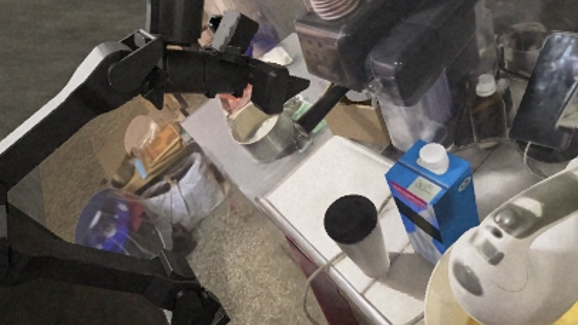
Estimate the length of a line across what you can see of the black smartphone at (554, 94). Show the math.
Actual span ≈ 17.7 cm
Endpoints: (536, 145), (577, 33)
Span in the image = √((577 − 536)² + (145 − 33)²) = 119 px
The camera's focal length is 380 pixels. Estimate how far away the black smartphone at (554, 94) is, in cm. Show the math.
Distance from the camera = focal length × actual span ÷ span in the image = 380 × 17.7 ÷ 119 = 56.5 cm
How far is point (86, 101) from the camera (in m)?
0.43
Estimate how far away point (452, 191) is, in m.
0.46
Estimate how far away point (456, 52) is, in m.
0.61
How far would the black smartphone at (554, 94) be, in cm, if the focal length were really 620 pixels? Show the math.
Distance from the camera = focal length × actual span ÷ span in the image = 620 × 17.7 ÷ 119 = 92.2 cm
